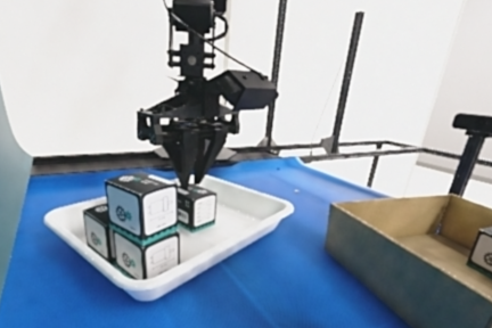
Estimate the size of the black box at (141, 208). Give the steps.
True size ≈ 7.2 cm
Opposite edges: (108, 210), (177, 207)
Size in pixels = √((177 − 108)² + (210 − 207)²) = 69 px
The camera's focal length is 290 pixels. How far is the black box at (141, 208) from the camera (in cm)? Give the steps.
Depth = focal length × true size ÷ size in pixels = 290 × 7.2 ÷ 69 = 30.3 cm
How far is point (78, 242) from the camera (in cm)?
31.4
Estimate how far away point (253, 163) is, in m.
0.805
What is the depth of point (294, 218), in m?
0.509
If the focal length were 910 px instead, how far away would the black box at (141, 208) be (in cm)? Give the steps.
Depth = focal length × true size ÷ size in pixels = 910 × 7.2 ÷ 69 = 95.0 cm
